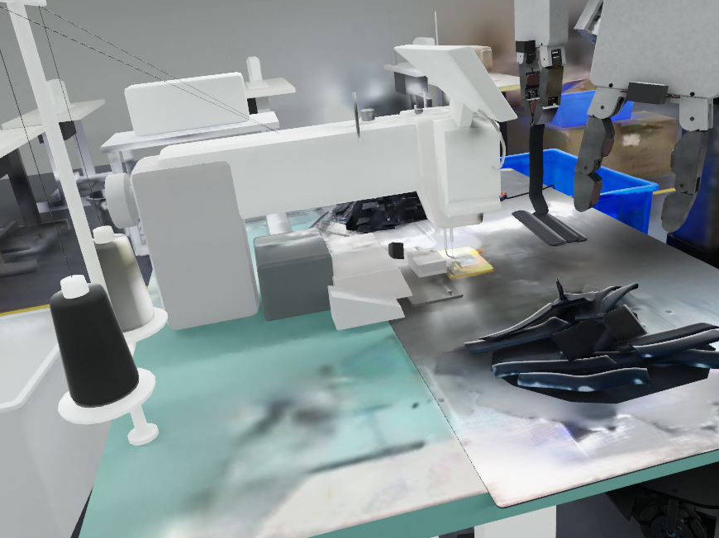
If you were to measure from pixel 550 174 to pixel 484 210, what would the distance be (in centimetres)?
131.2

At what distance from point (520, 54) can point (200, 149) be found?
0.720m

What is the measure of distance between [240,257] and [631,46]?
2.060 ft

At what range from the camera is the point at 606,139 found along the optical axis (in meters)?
0.781

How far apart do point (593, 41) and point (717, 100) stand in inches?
19.76

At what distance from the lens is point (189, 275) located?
3.157ft

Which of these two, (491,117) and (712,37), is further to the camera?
(491,117)

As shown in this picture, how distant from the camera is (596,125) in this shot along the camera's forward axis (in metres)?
0.782

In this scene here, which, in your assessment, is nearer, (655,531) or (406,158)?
(406,158)

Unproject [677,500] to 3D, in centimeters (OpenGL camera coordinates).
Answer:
(72.7, -53.0, -137.9)

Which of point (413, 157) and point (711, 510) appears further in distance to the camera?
point (711, 510)

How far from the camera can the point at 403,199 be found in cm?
137.5

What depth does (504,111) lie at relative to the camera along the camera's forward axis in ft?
2.604

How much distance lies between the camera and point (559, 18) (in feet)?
3.644

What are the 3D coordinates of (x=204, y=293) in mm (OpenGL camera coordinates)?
(-247, -39, -978)

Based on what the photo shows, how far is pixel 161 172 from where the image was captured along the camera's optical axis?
0.900 metres

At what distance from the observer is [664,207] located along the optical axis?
2.488 ft
